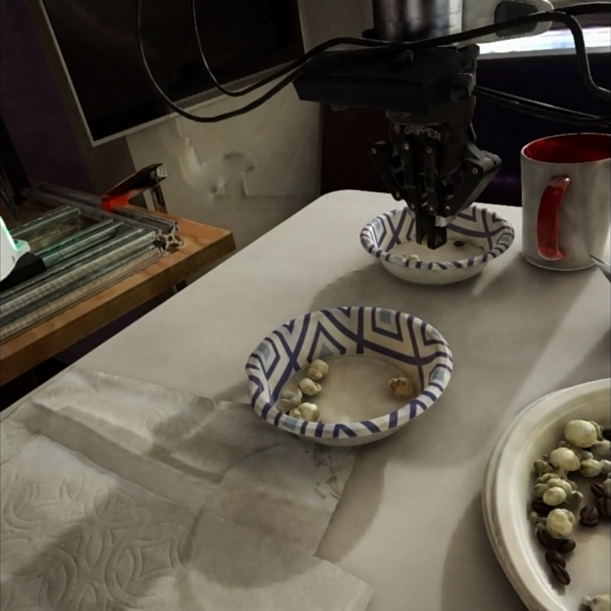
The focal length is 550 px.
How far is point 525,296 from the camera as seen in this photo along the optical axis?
49.3cm

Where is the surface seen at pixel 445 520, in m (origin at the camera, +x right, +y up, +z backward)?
(0.081, -0.124, -0.313)

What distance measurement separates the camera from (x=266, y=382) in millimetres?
389

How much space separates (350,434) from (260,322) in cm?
21.3

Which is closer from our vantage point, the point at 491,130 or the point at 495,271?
the point at 495,271

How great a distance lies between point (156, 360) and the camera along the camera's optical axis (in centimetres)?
49.1

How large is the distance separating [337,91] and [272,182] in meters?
0.848

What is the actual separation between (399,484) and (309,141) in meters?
1.107

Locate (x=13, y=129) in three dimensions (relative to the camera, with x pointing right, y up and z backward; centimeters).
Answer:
(-58.9, 35.6, -110.2)

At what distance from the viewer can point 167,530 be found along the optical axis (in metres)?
0.331

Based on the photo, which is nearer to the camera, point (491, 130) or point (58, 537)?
point (58, 537)

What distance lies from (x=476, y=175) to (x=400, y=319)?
5.36 inches

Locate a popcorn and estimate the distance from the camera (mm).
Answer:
(566,459), 318 mm

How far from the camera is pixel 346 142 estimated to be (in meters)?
1.311

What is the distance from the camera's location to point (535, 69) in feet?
3.424

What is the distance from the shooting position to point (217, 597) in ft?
0.953

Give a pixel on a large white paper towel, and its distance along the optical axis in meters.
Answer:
(208, 449), 0.383 meters

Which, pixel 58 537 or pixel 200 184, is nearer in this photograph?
pixel 58 537

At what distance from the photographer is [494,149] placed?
111.7 centimetres
